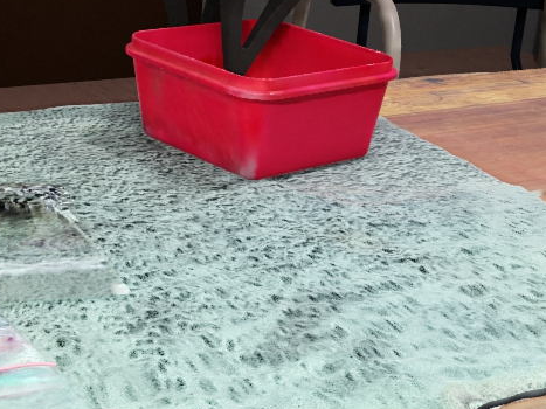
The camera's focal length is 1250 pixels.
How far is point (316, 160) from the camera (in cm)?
68.2
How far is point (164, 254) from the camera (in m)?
0.556
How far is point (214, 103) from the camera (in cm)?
65.0
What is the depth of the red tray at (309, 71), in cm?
69.4
